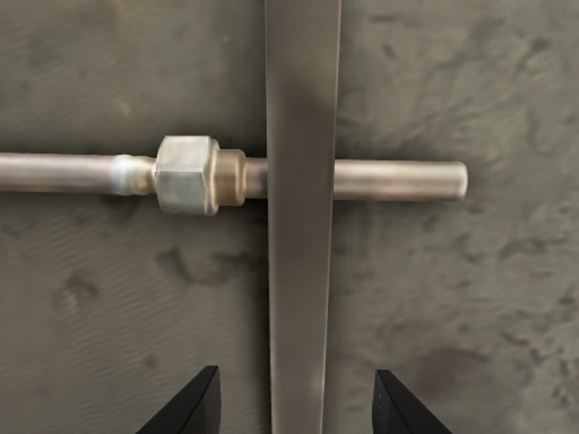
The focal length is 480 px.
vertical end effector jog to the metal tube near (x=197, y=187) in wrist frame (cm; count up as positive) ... +3
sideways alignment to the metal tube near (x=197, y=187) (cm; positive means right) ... -3
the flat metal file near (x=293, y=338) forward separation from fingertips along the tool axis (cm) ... 5
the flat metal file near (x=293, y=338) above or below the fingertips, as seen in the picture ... above
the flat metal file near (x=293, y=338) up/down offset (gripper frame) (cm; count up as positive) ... -3
